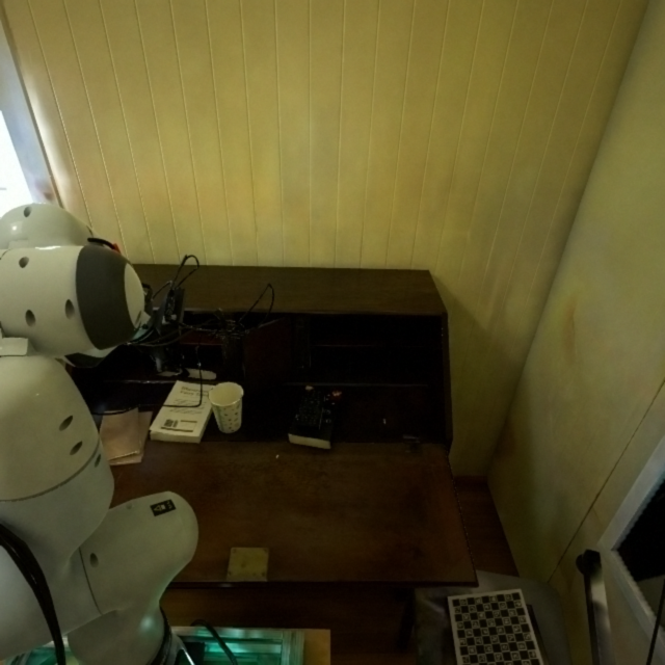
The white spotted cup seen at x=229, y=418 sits 1.109 metres from the camera.
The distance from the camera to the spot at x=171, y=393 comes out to 1.221 metres.
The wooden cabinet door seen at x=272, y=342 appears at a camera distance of 1.208 metres.
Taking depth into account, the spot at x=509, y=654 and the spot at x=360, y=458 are 0.543 metres apart.
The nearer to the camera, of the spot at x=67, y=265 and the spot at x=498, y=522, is the spot at x=67, y=265.
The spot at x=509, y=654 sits 0.998 metres from the camera.
